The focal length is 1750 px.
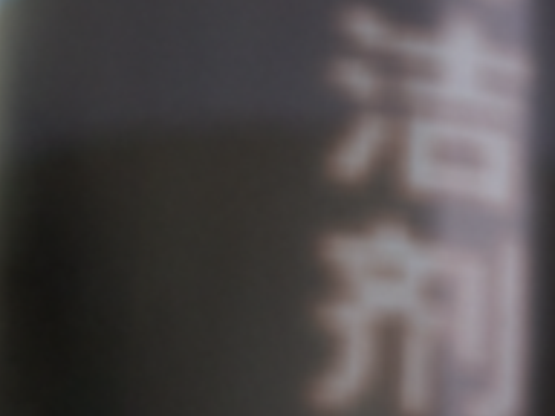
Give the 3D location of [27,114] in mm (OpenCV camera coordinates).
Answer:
(-16, -6, 111)

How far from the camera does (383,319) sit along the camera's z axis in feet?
0.323

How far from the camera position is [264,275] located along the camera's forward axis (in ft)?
0.325

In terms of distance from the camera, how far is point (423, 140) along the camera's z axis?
102 millimetres

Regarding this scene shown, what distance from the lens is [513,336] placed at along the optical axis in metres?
0.101

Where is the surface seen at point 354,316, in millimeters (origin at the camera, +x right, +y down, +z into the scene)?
(4, 6, 98)

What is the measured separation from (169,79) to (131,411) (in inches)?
0.79

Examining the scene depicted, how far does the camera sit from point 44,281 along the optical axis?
105mm

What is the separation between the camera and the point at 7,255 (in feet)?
0.356

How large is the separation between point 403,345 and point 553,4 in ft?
0.081

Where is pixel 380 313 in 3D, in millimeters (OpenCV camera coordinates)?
(6, 6, 99)

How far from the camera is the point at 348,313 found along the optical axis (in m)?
0.098

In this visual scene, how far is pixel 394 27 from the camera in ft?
0.340

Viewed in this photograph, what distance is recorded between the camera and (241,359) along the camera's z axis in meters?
0.098

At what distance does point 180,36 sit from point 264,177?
11 millimetres
